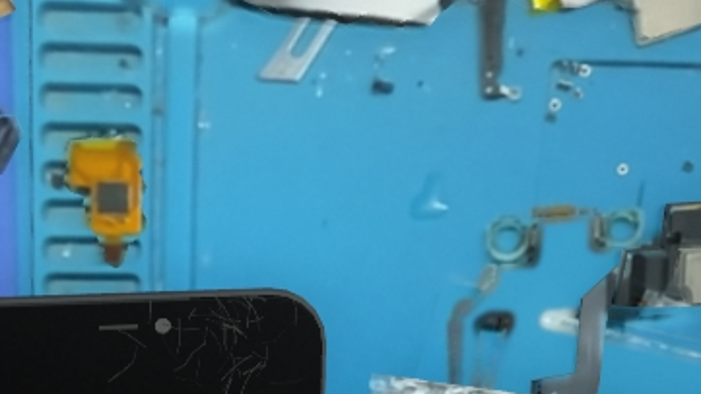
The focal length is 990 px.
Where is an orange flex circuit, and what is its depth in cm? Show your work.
Location: (119, 197)
Opposite edges: (96, 136), (118, 265)
Apparent size = √((118 − 96)² + (265 − 136)²) = 131 px
Actual size ≈ 2.2 cm
Depth = focal length × actual size / apparent size = 990 × 2.2 / 131 = 16.6 cm
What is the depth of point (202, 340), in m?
0.171
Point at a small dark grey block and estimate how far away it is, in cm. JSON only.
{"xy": [8, 132], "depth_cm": 16.3}
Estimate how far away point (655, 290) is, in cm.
17.9
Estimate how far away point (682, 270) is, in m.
0.177
